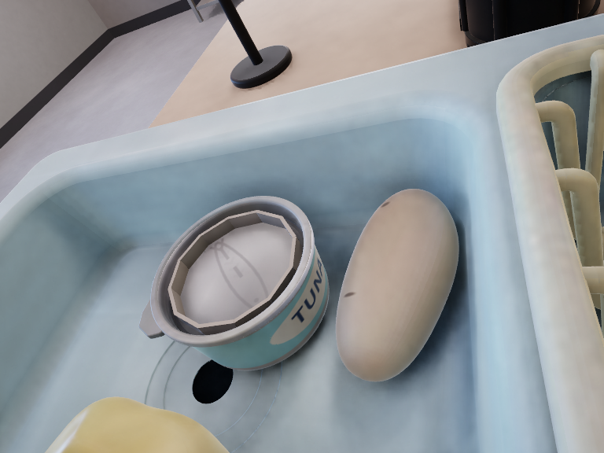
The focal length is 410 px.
How far does the point at <229, 14> lie from the point of view of this shot? (in cm)
40.6 centimeters
Does the brown potato at pixel <418, 233> fall at a range of less than 10 centimeters from the camera?
no
Identify whichever of the point at <406, 98> and the point at <332, 293> lies farther from the camera.
the point at <332, 293>
How far are the point at <398, 299> and the brown potato at pixel <418, 233> from each other? (in cm)
2.3 centimeters
